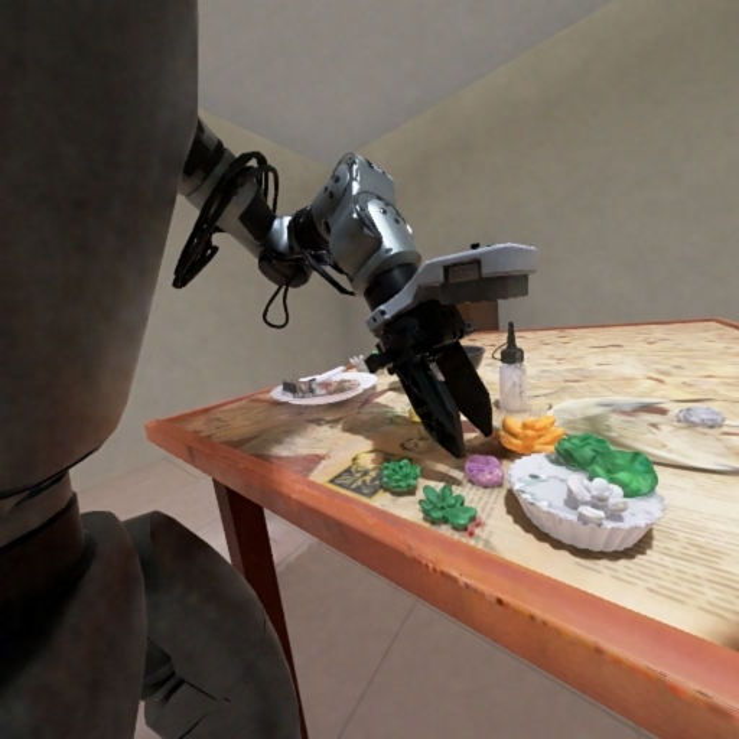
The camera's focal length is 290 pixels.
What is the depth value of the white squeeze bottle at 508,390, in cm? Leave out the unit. 31.7
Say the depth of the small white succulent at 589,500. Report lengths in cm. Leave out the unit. 13.3
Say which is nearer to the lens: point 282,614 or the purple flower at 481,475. purple flower at 481,475
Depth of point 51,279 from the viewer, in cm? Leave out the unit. 7.3
